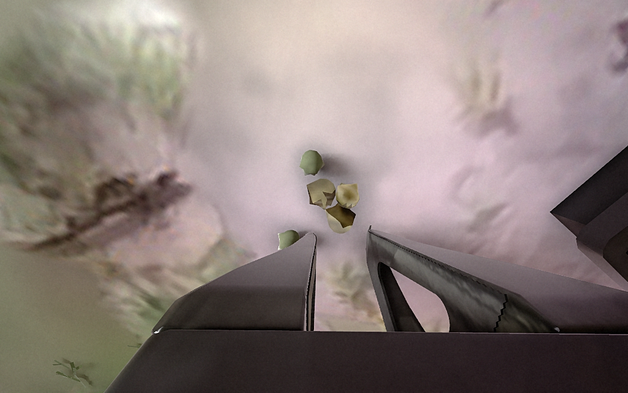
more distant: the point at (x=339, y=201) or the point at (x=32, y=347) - The point at (x=32, y=347)
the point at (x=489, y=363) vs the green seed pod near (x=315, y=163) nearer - The point at (x=489, y=363)
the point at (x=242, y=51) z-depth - 9.2 centimetres
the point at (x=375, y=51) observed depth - 9.2 centimetres
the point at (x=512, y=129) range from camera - 10.3 centimetres
